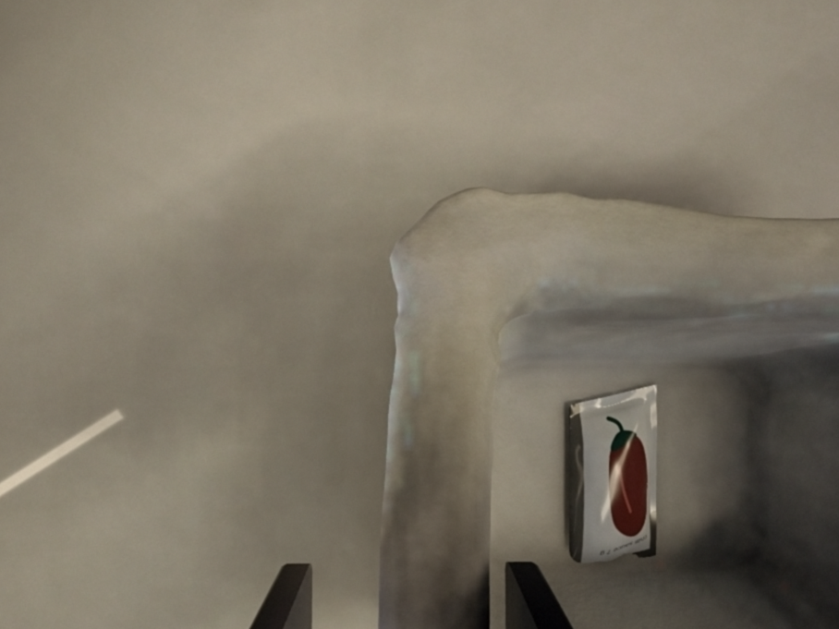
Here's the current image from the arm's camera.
Prompt: How far does the TCP still need to travel forward to reach the level of the small packet at (597, 491)?
A. 3.8 centimeters
B. 6.8 centimeters
C. 2.1 centimeters
Response: B

Prompt: How far must you still advance to be level with pixel (189, 482)?
A. 6.1 centimeters
B. 10.4 centimeters
Response: A

Prompt: Is the pointing axis of your fingers within 4 centimeters of the small packet at (597, 491)?
A. No
B. Yes
Response: A

Prompt: lateral delta fingertips to pixel (121, 185)
A. right 9.6 centimeters
B. left 9.6 centimeters
Response: B

